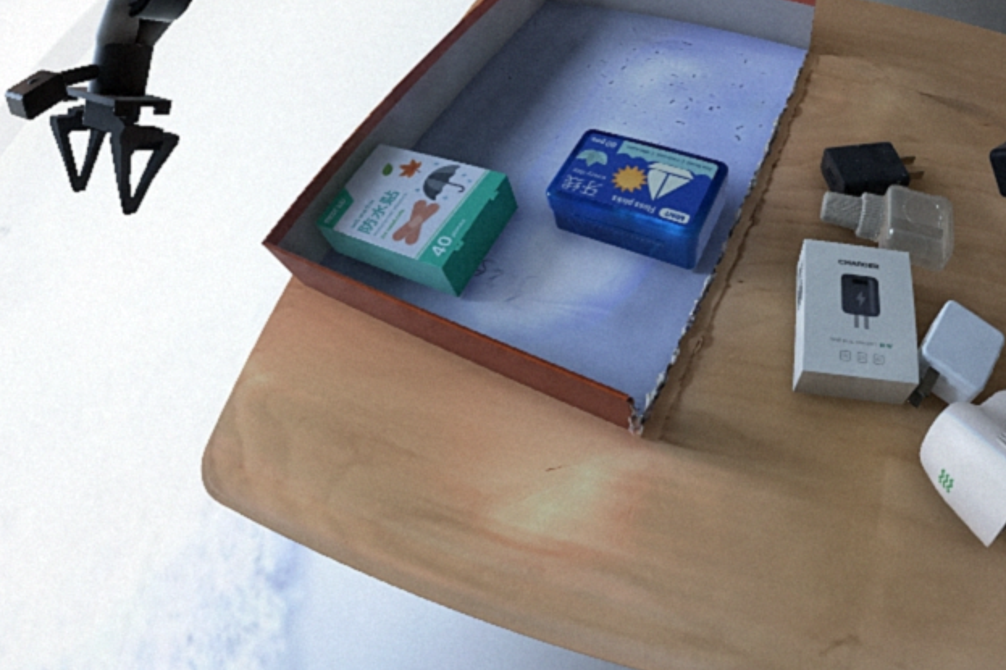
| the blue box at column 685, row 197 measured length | 0.087 m |
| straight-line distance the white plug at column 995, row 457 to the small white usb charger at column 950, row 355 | 0.061 m |
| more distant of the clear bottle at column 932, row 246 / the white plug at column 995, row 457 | the clear bottle |
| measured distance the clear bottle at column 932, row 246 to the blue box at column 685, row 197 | 0.132 m |
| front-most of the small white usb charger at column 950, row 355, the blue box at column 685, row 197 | the small white usb charger |
